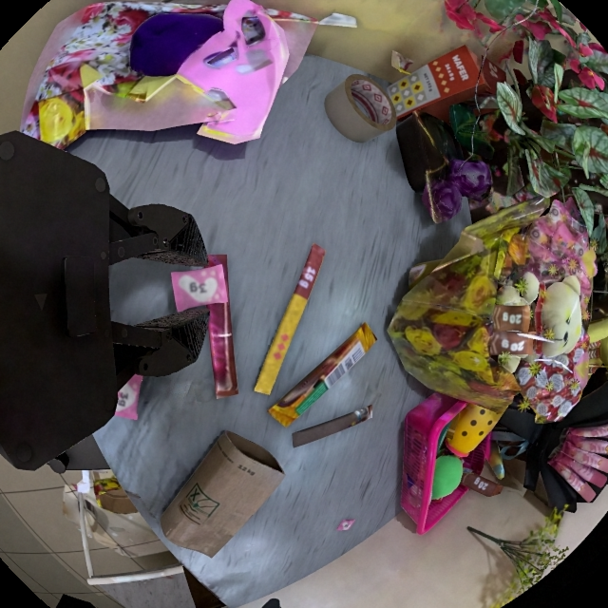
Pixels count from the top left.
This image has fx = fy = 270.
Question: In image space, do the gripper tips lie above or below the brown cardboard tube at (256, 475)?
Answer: Above

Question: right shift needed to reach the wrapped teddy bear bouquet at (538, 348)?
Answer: Yes

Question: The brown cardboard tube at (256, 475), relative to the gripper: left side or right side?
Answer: right

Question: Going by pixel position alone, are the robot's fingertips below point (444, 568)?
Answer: No

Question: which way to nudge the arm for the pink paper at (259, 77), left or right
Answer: right

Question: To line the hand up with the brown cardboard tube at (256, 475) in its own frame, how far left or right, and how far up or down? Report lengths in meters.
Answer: right 0.031 / down 0.172

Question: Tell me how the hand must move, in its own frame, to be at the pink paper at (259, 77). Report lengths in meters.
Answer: right 0.031 / up 0.207 / forward 0.020

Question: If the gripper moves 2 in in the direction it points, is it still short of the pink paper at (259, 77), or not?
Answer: No

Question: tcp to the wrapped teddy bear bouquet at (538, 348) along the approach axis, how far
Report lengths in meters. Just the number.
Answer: 0.054

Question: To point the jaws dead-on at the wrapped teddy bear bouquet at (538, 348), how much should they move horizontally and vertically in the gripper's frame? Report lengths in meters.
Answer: right 0.338 / down 0.065

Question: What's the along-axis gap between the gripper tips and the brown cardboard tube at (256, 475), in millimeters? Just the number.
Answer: 8

